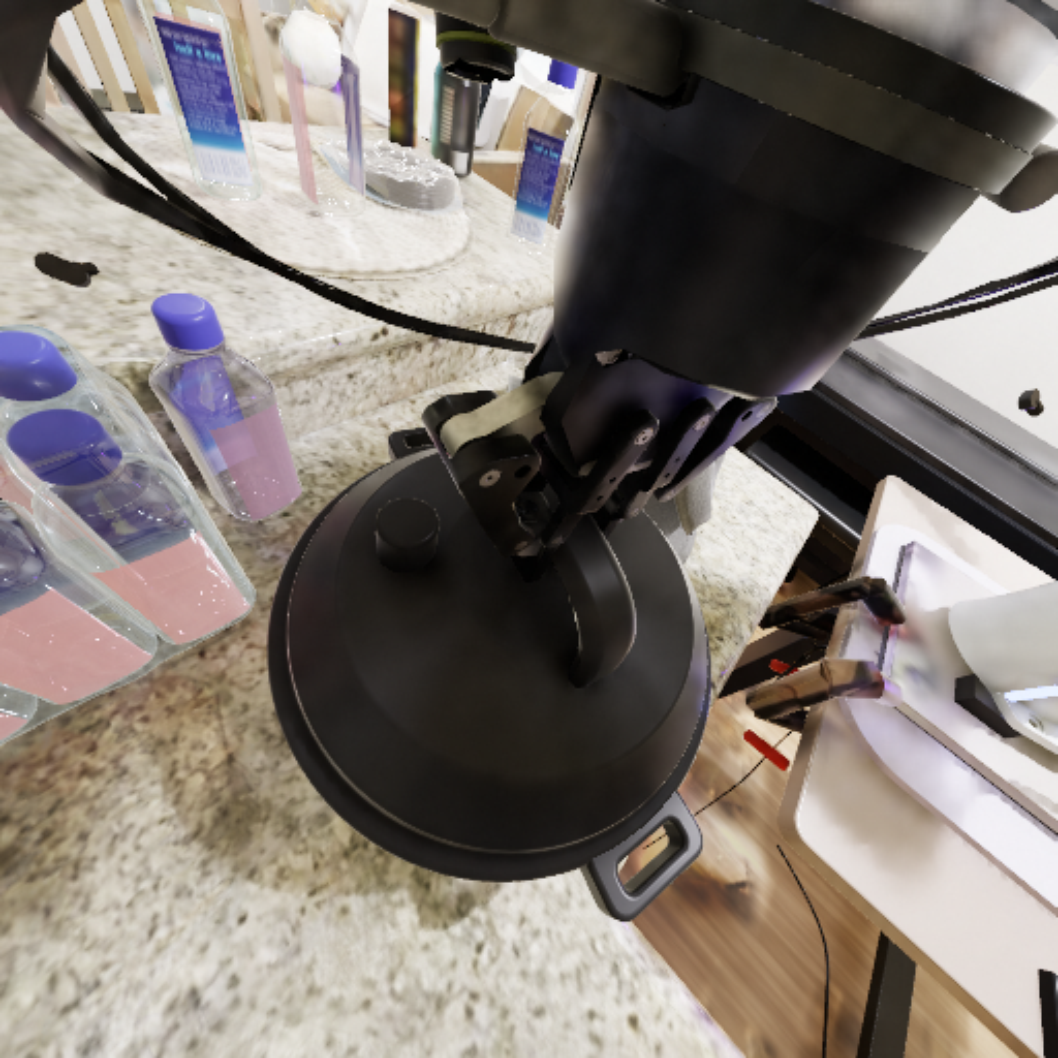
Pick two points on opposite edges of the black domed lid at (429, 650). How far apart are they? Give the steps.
True span: about 24.8 cm
Opposite edges: (274, 592), (698, 752)
Span in the image = sqrt((698 - 274)^2 + (752 - 592)^2) = 453 px
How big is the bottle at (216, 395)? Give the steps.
True span: about 17.3 cm
Opposite edges: (160, 295), (282, 510)
Span in the image = sqrt((282 - 160)^2 + (510 - 295)^2) = 247 px
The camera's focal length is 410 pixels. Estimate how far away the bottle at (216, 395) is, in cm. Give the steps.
Depth = focal length * true span / span in the image = 410 * 17.3 / 247 = 28.7 cm
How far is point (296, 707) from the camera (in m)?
0.197
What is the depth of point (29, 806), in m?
0.235
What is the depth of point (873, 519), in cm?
63.7
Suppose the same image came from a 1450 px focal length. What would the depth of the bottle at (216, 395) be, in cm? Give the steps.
Depth = focal length * true span / span in the image = 1450 * 17.3 / 247 = 101.6 cm
